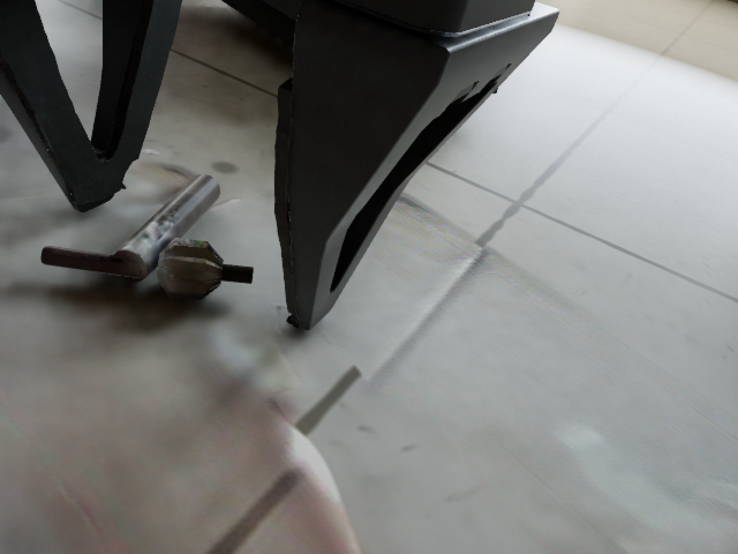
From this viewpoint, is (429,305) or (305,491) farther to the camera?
(429,305)

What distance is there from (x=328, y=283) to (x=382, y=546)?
0.171 ft

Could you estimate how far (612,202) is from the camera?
0.26 meters

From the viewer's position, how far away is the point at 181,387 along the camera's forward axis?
0.12 metres

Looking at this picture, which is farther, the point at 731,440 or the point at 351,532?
the point at 731,440

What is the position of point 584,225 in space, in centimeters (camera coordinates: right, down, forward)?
(8.1, -1.9, 23.1)

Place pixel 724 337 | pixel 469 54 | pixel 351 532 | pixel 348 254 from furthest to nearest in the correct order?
pixel 724 337 > pixel 348 254 > pixel 351 532 > pixel 469 54

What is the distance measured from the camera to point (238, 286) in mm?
150

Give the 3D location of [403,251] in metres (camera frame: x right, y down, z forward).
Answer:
(0.010, -0.008, 0.183)

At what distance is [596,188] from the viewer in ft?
0.88

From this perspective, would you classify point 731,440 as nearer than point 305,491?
No

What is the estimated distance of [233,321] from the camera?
0.14 meters

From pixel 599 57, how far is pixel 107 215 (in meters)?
0.50

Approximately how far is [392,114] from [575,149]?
250 millimetres

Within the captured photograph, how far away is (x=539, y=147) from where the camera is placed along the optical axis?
295 millimetres

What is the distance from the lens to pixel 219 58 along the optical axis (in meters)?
0.29

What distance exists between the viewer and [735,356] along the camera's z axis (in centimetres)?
17.9

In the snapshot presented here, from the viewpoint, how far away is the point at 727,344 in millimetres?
183

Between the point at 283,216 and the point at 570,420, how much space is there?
0.262 ft

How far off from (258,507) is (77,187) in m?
0.09

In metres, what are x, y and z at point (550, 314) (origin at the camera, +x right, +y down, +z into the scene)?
(0.051, 0.011, 0.174)

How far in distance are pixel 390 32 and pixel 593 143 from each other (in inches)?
10.84

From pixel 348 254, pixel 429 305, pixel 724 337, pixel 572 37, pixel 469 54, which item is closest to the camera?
pixel 469 54
